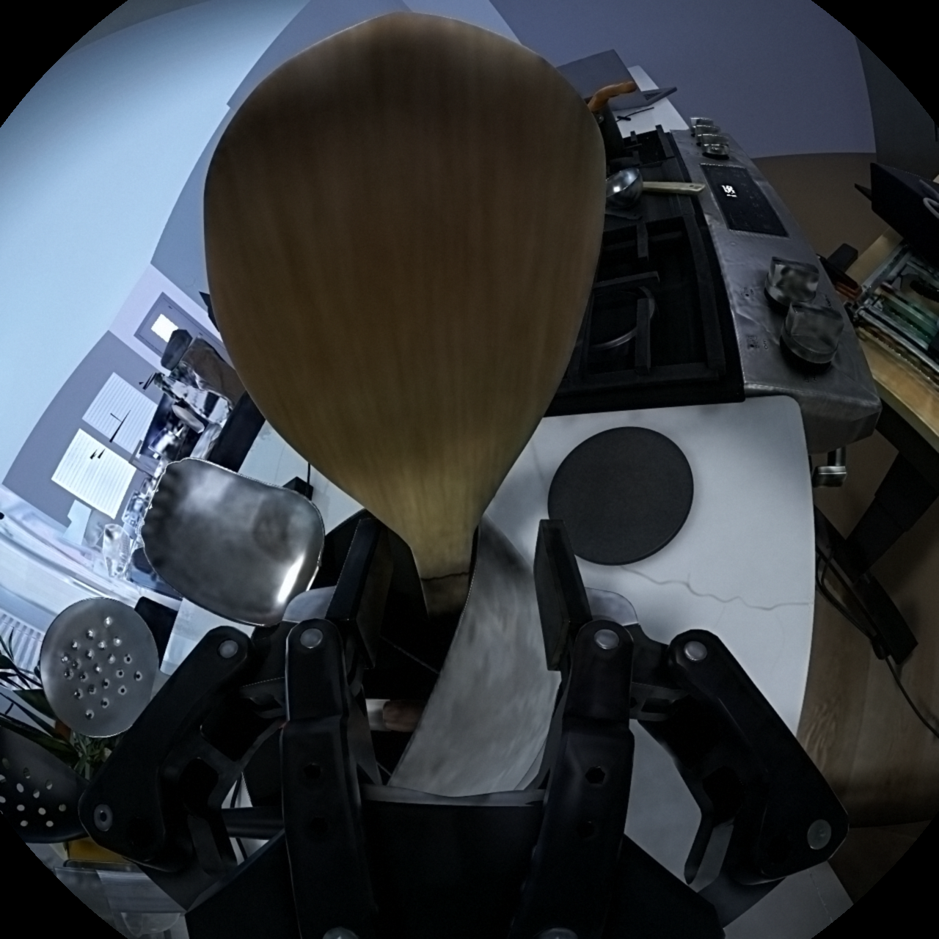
In the wrist camera image, what side-to-side and up-down translation aligns the tool tip with the stovetop grate at pixel (709, 312)?
a) right by 20.1 centimeters and down by 5.0 centimeters b) left by 20.1 centimeters and up by 5.0 centimeters c) right by 20.1 centimeters and up by 5.0 centimeters d) left by 20.1 centimeters and down by 5.0 centimeters
c
Determine the axial distance between the fingertips and the range knob at pixel (815, 337).
a) 15.0 centimeters b) 49.0 centimeters c) 27.1 centimeters d) 8.3 centimeters
a
Measure how far the range knob at pixel (815, 337) sits above or below the gripper's centerline in the wrist view.
a) up by 5.5 centimeters b) down by 5.5 centimeters
a
How far forward along the gripper's pointing direction does the stovetop grate at pixel (709, 312) sit relative to the gripper's fingertips?
a) 12.4 centimeters b) 21.1 centimeters
b
the 3d offset from hand to the surface at (399, 562) in hand frame
a) right by 3.8 centimeters, down by 8.2 centimeters and forward by 7.4 centimeters b) left by 3.8 centimeters, down by 8.2 centimeters and forward by 7.4 centimeters c) left by 3.8 centimeters, up by 8.2 centimeters and forward by 7.4 centimeters d) right by 3.8 centimeters, up by 8.2 centimeters and forward by 7.4 centimeters
b
